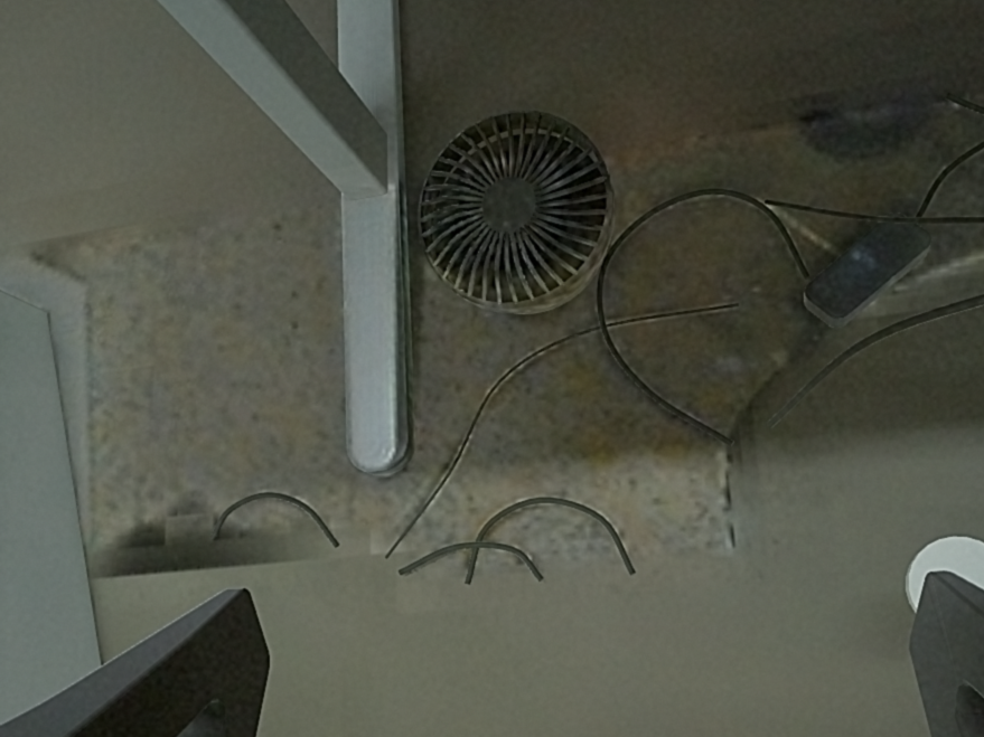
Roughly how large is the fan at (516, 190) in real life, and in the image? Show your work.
Actual size: about 21.4 cm
Endpoints: (516, 110), (516, 314)
Size in pixels = 314 - 110 = 204 px
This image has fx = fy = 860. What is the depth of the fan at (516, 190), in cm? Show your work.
Distance = focal length * actual size / size in pixels = 860 * 21.4 / 204 = 90.2 cm
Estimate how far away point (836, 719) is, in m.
0.786
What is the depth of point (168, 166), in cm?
109.8
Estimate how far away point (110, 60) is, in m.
1.158
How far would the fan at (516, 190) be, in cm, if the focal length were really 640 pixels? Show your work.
Distance = focal length * actual size / size in pixels = 640 * 21.4 / 204 = 67.1 cm
